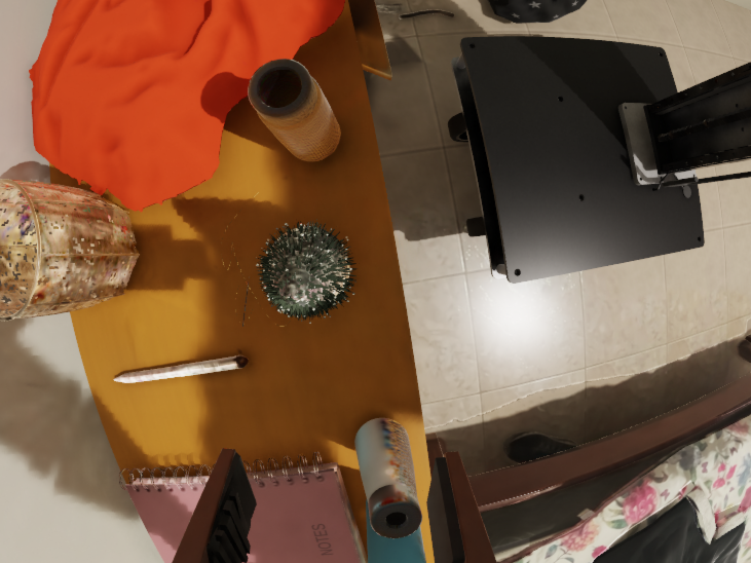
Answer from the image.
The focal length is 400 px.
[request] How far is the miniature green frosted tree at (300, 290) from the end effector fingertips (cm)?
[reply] around 6.9 cm
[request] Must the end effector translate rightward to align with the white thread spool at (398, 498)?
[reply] yes
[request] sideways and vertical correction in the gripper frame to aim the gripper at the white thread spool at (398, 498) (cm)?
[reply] 2.7 cm right; 8.4 cm down
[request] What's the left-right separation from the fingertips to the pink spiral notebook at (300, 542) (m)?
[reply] 0.047 m left
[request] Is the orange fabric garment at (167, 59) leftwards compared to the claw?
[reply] yes
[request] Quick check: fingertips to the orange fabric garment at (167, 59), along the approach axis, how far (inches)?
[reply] around 7.3 in
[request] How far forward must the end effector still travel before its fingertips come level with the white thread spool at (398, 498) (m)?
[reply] around 0.051 m
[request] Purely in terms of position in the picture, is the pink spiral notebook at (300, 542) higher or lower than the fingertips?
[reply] lower
